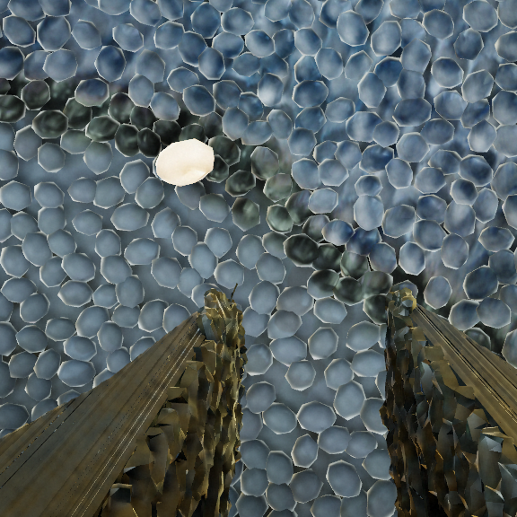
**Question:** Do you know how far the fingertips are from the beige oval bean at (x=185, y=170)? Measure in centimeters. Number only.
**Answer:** 8.3

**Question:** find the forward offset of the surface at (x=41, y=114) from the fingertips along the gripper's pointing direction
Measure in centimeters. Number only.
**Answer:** 9.2

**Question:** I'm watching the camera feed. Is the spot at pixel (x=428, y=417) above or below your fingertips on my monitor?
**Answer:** below

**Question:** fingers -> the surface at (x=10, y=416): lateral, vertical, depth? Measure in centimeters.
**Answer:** left 7.9, then down 6.8, then forward 5.2

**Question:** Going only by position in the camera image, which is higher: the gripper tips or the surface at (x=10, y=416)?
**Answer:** the gripper tips

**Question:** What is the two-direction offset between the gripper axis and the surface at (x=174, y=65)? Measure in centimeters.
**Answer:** left 3.6, then up 1.2

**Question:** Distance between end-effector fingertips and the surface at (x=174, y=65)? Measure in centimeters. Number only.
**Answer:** 11.3

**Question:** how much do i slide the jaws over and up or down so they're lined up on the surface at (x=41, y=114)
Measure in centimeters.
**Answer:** left 7.0, then up 0.3

